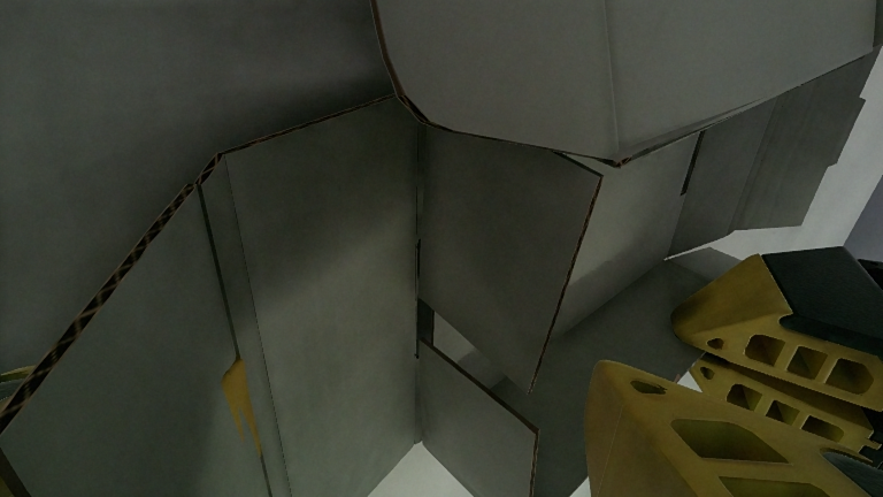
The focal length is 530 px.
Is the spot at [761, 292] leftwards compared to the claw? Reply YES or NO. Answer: NO
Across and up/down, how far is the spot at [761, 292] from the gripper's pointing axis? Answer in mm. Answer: right 104 mm / down 34 mm
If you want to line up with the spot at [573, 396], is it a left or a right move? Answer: right
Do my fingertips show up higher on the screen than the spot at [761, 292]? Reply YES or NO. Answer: NO
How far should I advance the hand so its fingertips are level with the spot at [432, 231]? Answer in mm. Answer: ~23 mm
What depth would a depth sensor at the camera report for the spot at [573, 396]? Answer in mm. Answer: ~162 mm
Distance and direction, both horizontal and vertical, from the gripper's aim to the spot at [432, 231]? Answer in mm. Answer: right 1 mm / up 16 mm
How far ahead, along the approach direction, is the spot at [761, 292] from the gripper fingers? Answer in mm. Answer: ~76 mm
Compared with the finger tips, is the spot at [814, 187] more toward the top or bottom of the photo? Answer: top
